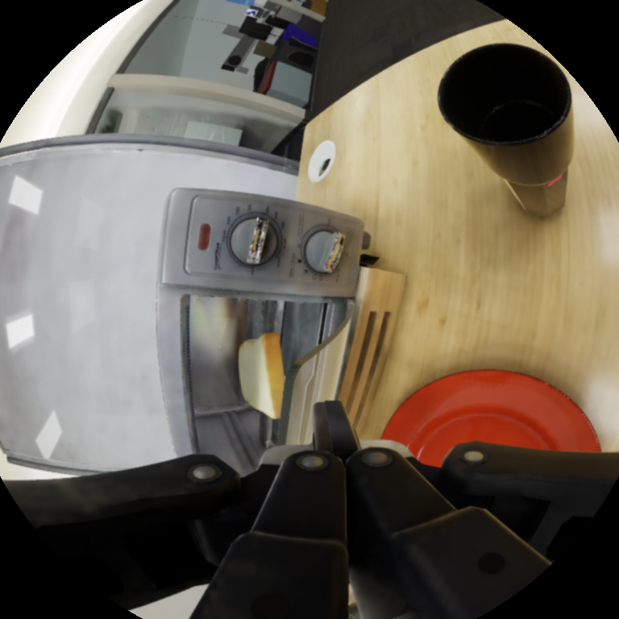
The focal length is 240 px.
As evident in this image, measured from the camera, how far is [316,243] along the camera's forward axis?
19.5 centimetres

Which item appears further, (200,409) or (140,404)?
(140,404)

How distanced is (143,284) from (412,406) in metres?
0.638

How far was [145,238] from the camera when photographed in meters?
0.508

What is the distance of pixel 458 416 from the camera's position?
191mm

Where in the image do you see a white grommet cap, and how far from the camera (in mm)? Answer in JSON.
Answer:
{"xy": [326, 151], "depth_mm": 385}

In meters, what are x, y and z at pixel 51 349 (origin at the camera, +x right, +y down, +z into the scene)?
(-0.713, 0.111, 0.390)

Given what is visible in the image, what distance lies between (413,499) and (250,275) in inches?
7.02

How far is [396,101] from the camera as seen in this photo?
0.802ft

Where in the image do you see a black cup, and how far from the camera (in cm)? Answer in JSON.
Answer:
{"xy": [519, 154], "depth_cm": 6.2}

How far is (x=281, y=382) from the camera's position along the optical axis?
0.290 metres

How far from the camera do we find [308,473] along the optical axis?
0.034 metres

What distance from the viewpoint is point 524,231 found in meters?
0.143

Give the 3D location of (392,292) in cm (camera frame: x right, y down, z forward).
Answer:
(8.9, -1.8, 25.0)

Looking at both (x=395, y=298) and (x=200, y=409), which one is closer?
(x=395, y=298)

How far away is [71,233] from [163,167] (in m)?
0.310

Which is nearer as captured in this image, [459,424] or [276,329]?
[459,424]

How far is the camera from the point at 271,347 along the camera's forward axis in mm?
293

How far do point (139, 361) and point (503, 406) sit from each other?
0.743 meters
